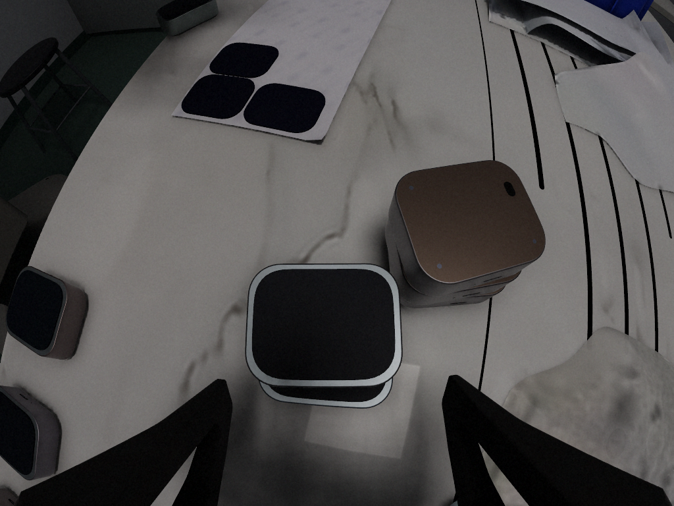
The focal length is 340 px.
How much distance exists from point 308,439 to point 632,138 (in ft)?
1.127

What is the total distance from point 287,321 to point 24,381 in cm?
20.0

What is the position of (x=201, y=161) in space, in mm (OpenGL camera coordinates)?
(-86, 59, -198)

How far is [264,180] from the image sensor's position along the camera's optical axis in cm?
19.2

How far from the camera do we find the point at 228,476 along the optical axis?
13.5cm

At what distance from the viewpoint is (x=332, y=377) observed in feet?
0.369

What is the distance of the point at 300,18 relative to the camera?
0.827 ft

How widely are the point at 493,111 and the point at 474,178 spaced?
5.27 inches

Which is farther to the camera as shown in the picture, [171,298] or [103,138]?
[103,138]

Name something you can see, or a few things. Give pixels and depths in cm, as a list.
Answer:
- white backing sheet (314, 45): 23.7 cm

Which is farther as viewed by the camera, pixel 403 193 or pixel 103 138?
pixel 103 138

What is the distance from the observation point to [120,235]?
0.590 feet

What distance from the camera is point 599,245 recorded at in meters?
0.180

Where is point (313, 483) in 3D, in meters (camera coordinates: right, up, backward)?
(-0.011, -0.110, -0.135)

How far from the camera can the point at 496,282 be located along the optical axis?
13.0 cm

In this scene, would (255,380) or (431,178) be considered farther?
(255,380)

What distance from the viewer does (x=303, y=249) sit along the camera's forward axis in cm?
17.7

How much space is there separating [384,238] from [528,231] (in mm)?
80
